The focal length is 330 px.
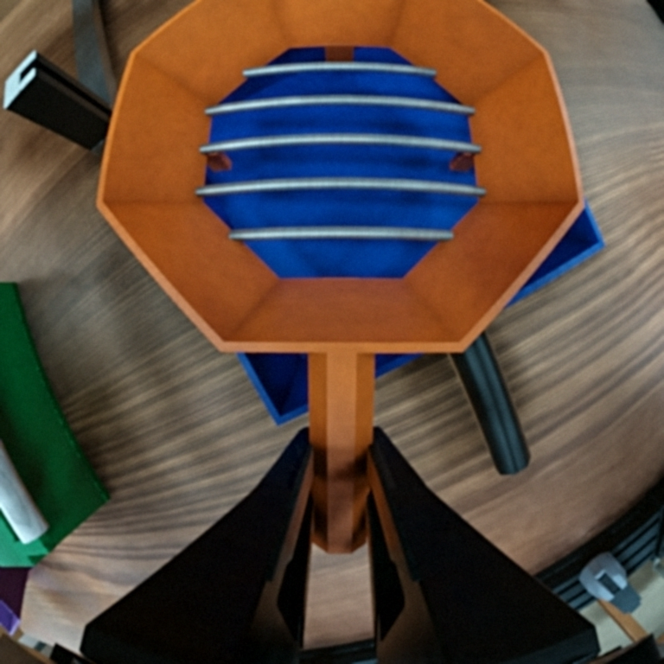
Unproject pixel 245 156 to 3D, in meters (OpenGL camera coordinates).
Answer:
(-0.038, 0.077, -0.127)

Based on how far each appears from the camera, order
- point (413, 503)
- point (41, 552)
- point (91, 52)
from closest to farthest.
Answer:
point (413, 503) < point (41, 552) < point (91, 52)

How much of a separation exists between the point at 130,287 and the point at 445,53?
171 millimetres

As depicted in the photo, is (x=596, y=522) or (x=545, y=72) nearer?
(x=545, y=72)

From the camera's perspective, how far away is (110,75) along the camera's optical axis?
0.396 feet

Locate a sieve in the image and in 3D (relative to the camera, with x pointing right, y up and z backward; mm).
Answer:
(156, 95), at (-58, 79, -80)

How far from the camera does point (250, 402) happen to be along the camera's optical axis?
14.1 cm

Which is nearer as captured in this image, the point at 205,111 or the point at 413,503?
the point at 413,503

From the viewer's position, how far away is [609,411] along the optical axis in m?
0.13

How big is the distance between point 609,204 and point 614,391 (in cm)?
10.0

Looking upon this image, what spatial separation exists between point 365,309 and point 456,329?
2.5 centimetres

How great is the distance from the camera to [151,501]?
0.15 meters

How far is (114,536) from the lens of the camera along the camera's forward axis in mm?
158

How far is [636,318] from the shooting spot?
0.13 m

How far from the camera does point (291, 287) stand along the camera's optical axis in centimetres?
10.2

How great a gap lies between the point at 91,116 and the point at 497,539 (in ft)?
0.97

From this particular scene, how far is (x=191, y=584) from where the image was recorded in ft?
0.10

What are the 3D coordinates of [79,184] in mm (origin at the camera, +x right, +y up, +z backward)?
(-142, 83, -135)
